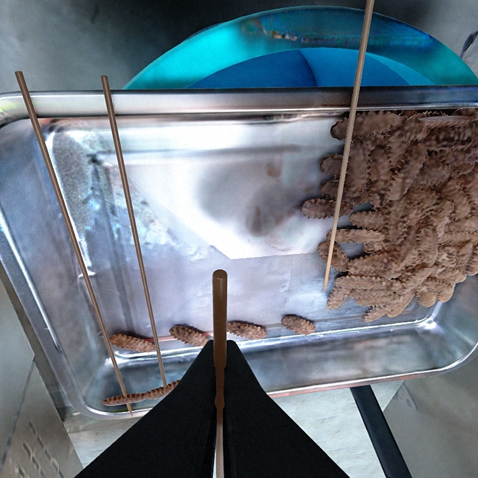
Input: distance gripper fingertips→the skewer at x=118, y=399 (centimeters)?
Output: Looks like 25 centimetres.
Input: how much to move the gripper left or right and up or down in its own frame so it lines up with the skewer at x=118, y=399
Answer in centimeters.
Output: Move the gripper 10 centimetres left and 17 centimetres down.
